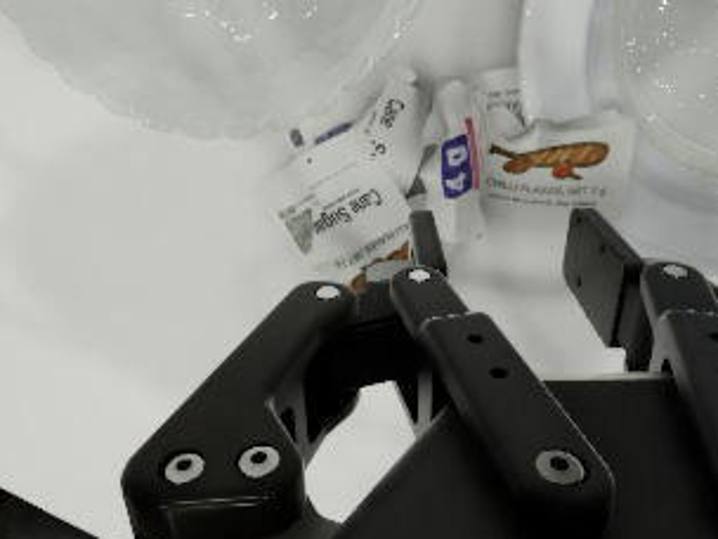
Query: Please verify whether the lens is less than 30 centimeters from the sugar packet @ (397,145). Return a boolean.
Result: True
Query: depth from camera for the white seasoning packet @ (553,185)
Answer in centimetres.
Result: 22.0 centimeters.
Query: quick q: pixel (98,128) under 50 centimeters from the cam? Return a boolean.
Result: True
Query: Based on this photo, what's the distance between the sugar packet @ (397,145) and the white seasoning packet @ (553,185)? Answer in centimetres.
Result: 6.1 centimeters.
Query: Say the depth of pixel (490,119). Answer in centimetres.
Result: 21.1 centimeters.
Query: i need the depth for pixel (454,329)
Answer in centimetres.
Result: 9.7 centimeters.
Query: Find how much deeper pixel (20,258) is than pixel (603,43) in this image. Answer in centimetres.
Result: 4.8 centimeters.
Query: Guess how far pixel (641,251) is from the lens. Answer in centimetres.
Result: 23.5 centimeters.
